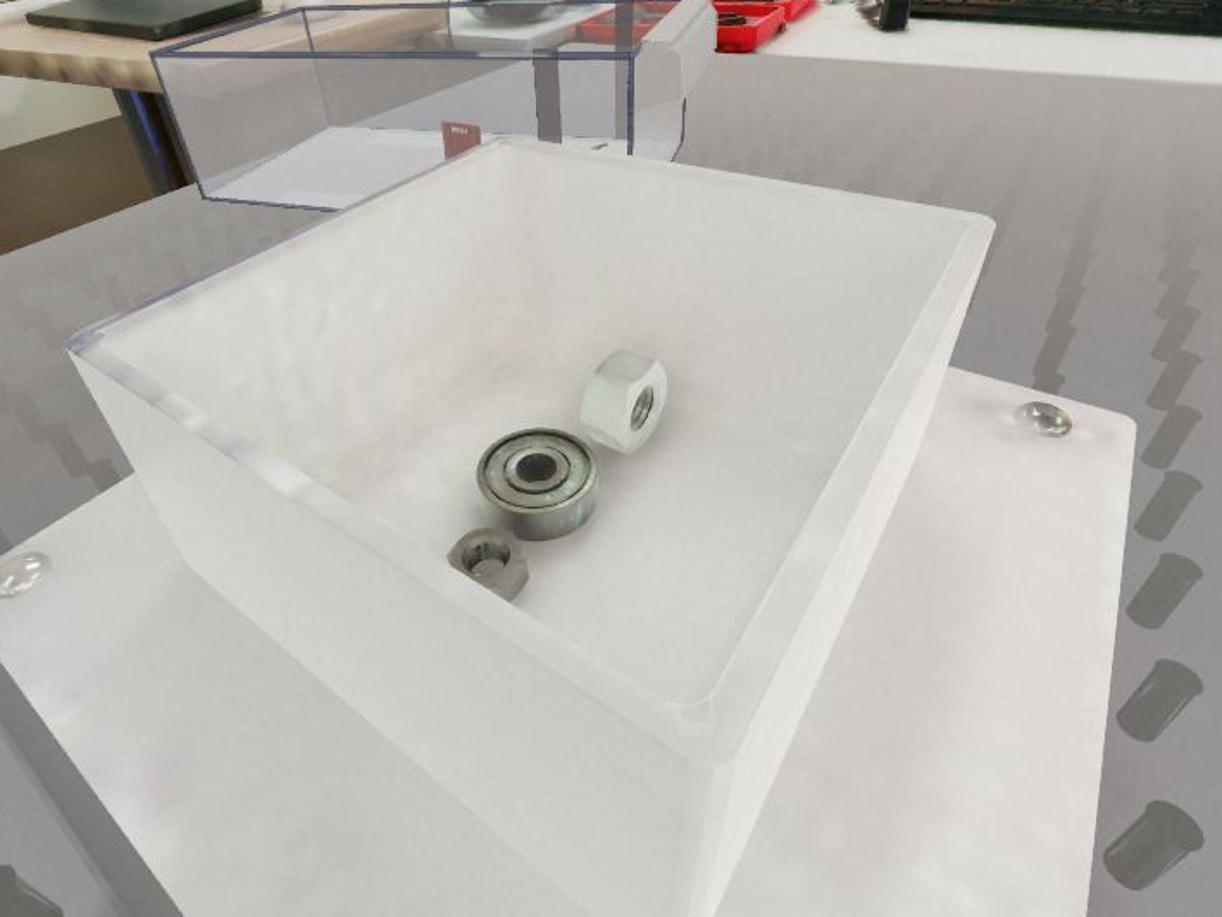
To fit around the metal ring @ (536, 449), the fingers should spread 0.023 m.
